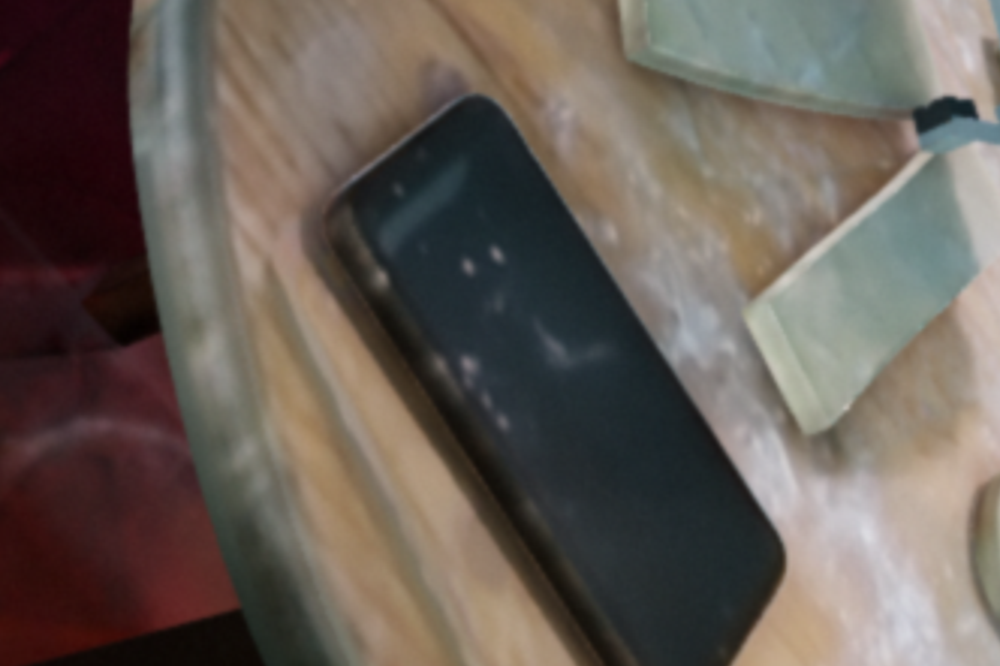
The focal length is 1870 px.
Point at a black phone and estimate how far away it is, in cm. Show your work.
Pixel: (480, 357)
Endpoints: (394, 144), (734, 664)
Apparent size = √((734 - 394)² + (664 - 144)²) = 621 px
True size ≈ 16.3 cm
Distance from the camera = focal length × true size / apparent size = 1870 × 16.3 / 621 = 49.1 cm
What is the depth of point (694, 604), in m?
0.49
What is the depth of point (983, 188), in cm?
68.6
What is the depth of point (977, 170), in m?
0.69
